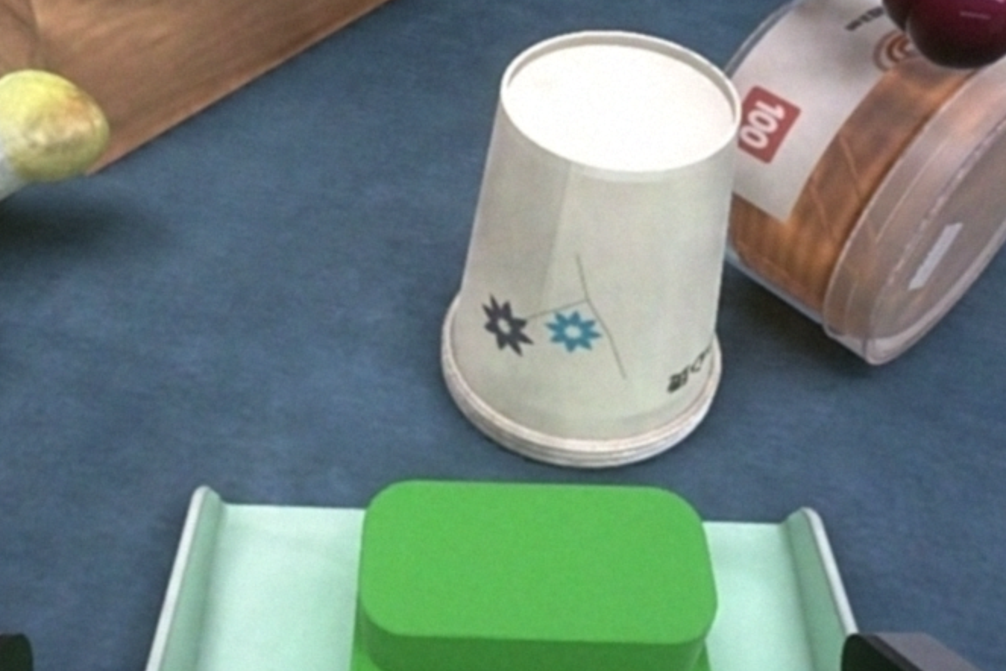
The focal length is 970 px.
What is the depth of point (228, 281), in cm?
28.7
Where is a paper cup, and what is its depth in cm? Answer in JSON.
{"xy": [572, 462], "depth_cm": 23.8}
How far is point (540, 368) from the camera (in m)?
0.224
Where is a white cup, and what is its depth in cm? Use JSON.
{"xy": [630, 132], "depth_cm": 20.1}
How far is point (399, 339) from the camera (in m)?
0.271
